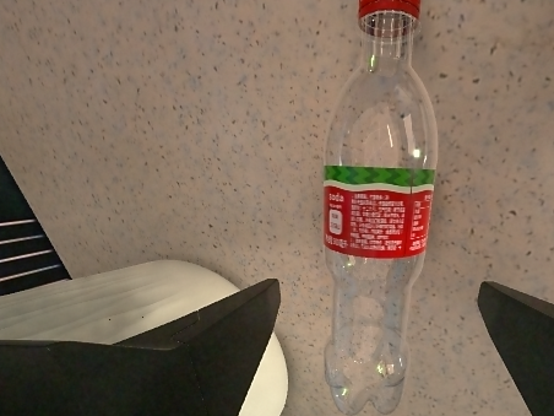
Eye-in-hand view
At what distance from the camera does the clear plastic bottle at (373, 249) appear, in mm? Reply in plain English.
The clear plastic bottle at (373, 249) sits 129mm from the camera.
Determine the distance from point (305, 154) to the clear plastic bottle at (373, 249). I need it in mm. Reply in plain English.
The segment joining point (305, 154) and the clear plastic bottle at (373, 249) has a length of 103mm.
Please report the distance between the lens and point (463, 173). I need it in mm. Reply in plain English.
The distance from the camera to point (463, 173) is 152mm.
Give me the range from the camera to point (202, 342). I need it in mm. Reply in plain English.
Looking through the camera, point (202, 342) is about 64mm away.
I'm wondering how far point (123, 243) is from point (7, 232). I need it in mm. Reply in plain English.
Point (123, 243) lies at a distance from point (7, 232) of about 133mm.
